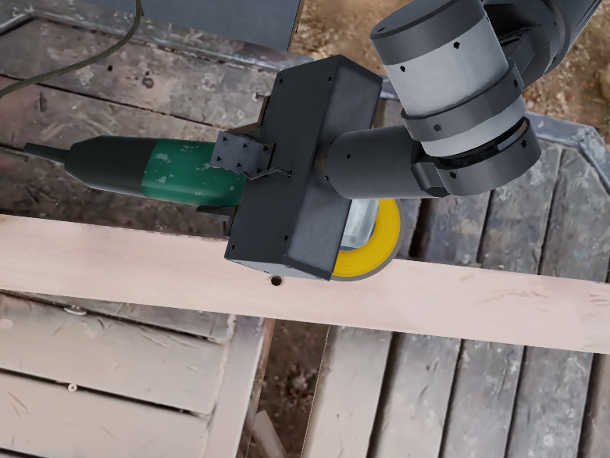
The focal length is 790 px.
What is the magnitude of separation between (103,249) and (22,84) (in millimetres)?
182

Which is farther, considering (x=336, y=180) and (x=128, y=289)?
(x=128, y=289)

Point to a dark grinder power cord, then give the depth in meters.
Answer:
(123, 41), 0.832 meters

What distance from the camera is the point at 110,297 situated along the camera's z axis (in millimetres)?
747

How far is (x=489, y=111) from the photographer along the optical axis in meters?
0.40

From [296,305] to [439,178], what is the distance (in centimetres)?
33.2

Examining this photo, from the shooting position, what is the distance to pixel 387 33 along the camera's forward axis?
0.40 m

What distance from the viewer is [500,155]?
0.41m

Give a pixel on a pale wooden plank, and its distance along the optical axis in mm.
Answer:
[467,309], 773 mm

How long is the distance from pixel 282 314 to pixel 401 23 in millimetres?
411

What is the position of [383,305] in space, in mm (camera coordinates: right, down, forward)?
(77, 75, 767)

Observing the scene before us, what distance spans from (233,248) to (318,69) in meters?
0.15

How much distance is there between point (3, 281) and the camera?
0.74 meters

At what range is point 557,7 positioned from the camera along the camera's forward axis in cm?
47.2

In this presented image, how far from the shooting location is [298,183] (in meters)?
0.55

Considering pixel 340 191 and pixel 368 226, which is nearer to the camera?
pixel 340 191

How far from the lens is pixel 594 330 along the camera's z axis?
0.78 meters

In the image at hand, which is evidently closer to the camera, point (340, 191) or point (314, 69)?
point (340, 191)

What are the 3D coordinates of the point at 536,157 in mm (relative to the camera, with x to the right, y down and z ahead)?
(125, -38, 425)
